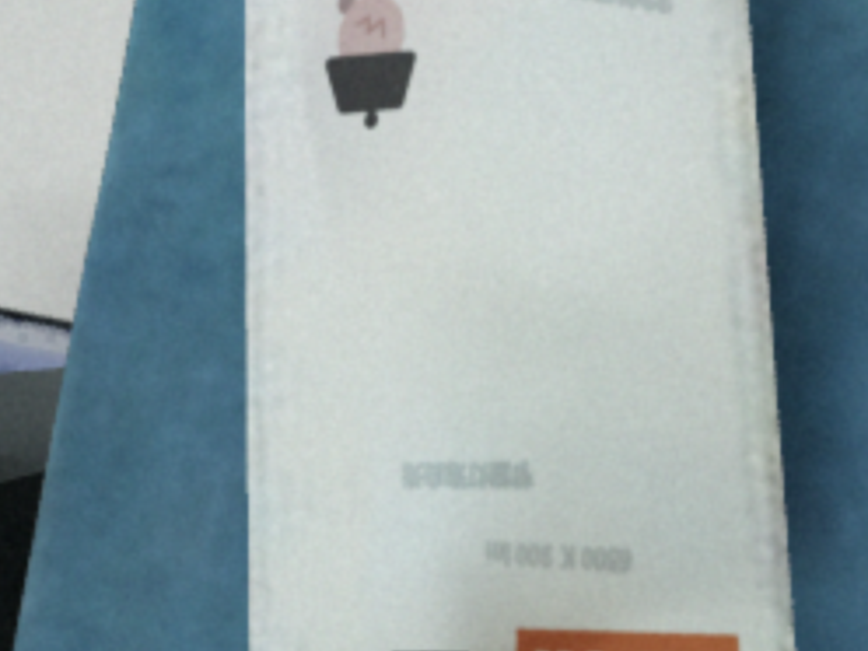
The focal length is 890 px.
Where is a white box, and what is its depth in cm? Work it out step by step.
Location: (411, 484)
Edge pixels: (248, 270), (762, 234)
Apparent size = √((762 - 248)² + (270 - 234)²) = 515 px
Physical size ≈ 10.2 cm
Depth = focal length × physical size / apparent size = 890 × 10.2 / 515 = 17.6 cm
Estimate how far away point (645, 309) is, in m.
0.167
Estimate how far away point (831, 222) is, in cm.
24.5
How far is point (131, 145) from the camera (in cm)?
30.2
